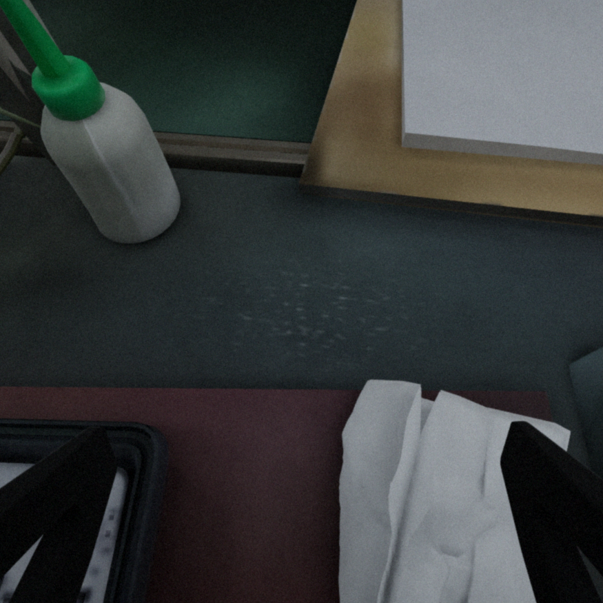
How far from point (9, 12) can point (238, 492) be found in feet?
0.767

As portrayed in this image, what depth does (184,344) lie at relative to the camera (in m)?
0.271

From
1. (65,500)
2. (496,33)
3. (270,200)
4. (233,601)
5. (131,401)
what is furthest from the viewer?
(496,33)

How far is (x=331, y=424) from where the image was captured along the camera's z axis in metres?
0.227

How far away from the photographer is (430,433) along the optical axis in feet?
0.576

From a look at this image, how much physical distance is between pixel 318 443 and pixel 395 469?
60mm

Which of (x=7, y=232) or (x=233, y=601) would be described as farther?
(x=7, y=232)

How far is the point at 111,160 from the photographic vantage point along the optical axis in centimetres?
23.1

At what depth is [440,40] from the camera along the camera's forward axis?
0.328 metres

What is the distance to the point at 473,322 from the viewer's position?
263 mm

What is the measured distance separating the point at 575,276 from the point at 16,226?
38.5 centimetres

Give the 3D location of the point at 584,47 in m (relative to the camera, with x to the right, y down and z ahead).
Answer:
(0.229, -0.205, 0.319)

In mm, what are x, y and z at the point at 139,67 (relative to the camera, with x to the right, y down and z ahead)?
(-140, -204, 368)

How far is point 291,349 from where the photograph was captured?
26.5cm

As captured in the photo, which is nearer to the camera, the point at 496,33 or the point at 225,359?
the point at 225,359

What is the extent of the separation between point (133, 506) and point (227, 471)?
4.9 centimetres

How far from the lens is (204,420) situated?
23.2 cm
